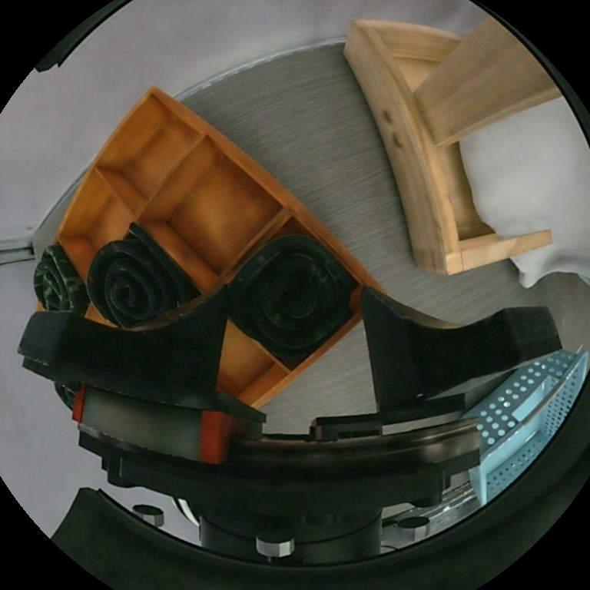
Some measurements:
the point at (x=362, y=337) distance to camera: 8.4 inches
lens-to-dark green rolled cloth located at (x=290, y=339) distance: 6.2 inches
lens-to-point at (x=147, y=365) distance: 2.5 inches
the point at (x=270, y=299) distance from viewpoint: 5.7 inches
